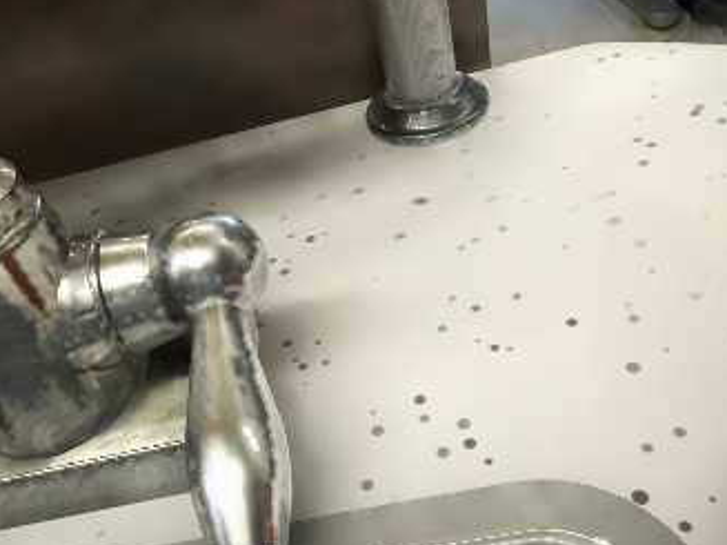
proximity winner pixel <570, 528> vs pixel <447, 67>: pixel <570, 528>
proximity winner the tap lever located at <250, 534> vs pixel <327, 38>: tap lever located at <250, 534>
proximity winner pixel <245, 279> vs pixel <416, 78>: pixel <245, 279>
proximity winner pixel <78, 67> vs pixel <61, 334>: pixel <61, 334>
